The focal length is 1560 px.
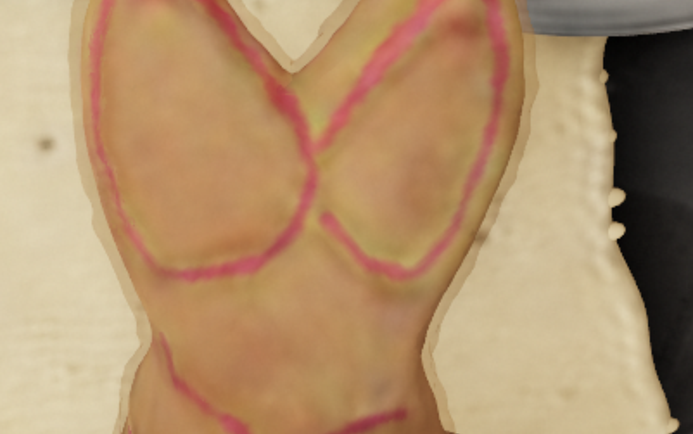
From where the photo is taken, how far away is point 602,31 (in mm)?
141

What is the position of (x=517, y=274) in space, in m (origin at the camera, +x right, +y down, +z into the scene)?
(0.019, 0.006, 0.178)

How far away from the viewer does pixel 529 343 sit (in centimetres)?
18.2

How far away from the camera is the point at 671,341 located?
0.624 feet

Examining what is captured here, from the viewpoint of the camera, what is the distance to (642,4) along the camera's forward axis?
0.140 m

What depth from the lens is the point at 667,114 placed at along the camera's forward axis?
0.177 meters

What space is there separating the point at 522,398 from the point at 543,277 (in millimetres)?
16

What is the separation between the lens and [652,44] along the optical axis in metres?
0.173

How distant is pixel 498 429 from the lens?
0.187m

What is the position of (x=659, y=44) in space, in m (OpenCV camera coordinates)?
(0.034, -0.019, 0.173)

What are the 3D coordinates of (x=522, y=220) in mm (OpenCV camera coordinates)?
(20, 0, 175)

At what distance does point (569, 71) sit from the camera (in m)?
0.166

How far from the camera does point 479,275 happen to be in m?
0.178
